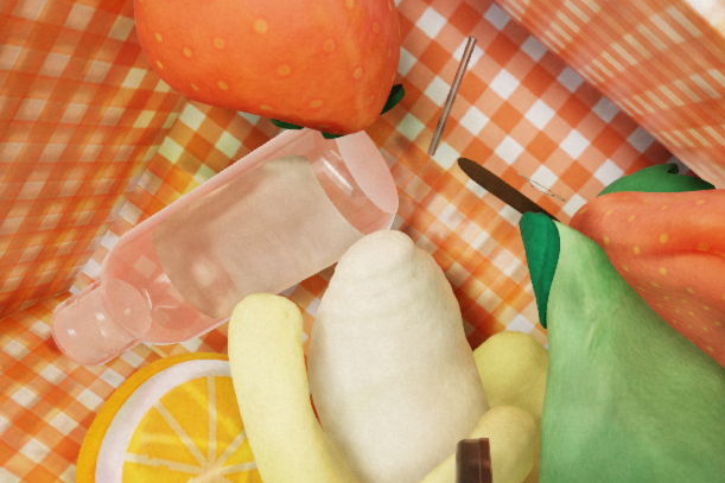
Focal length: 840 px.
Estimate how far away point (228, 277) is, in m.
0.190
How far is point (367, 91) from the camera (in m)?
0.156
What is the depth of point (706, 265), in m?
0.146
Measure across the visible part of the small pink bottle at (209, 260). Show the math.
Physical size ≈ 9.5 cm
Endpoints: (64, 353), (379, 152)
Apparent size = √((379 − 64)² + (353 − 152)²) = 374 px
